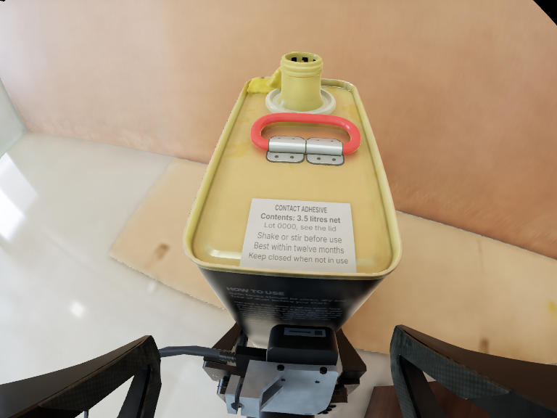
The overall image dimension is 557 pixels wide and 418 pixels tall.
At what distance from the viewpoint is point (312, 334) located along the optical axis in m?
0.14

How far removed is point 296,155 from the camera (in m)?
0.13

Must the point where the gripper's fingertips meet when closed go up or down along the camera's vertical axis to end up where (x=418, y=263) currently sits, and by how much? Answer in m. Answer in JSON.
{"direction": "down", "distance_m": 0.030}

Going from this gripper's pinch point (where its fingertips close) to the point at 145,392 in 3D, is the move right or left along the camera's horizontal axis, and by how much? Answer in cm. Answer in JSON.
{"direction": "left", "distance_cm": 4.7}

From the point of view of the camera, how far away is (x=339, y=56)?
263mm

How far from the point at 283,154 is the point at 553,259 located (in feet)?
2.10

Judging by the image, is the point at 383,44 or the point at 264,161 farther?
the point at 383,44

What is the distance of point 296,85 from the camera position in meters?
0.15

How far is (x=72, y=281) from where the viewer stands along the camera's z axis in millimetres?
337

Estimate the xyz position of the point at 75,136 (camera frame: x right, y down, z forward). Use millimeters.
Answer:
(-656, -234, 622)

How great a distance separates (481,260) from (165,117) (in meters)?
0.64

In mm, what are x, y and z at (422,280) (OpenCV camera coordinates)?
(215, 107, 330)

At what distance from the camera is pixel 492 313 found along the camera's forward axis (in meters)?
0.28

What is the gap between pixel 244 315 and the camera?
142 mm

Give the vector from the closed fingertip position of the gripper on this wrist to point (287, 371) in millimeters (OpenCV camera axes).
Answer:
(8, 37, 37)

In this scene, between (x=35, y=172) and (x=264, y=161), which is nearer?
(x=264, y=161)

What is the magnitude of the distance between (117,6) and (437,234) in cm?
66.6

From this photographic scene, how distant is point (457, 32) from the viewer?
181 mm

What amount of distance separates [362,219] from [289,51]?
0.27m

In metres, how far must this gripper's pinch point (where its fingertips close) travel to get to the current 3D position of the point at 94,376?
0.06

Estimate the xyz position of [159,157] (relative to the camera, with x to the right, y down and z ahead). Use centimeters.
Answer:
(-27.0, -11.6, 52.8)

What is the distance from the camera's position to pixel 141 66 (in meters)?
0.36

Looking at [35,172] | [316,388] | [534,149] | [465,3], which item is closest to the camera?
[316,388]

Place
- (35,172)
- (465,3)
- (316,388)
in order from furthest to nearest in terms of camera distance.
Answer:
(35,172) > (465,3) > (316,388)

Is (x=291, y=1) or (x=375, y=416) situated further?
(x=291, y=1)

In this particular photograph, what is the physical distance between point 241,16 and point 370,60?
0.17 meters

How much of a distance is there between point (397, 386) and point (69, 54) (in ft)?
2.40
